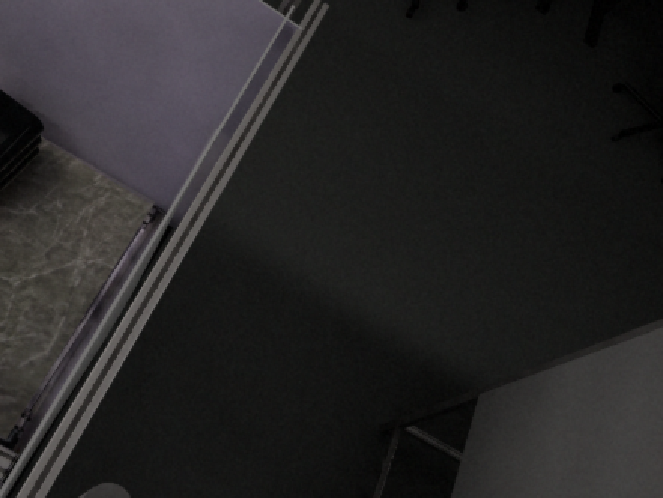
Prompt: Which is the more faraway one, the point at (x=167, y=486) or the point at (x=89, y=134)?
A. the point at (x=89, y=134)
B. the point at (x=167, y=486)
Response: B

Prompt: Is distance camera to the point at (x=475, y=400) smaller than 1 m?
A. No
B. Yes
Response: A

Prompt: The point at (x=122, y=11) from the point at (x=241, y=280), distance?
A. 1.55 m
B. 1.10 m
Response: A

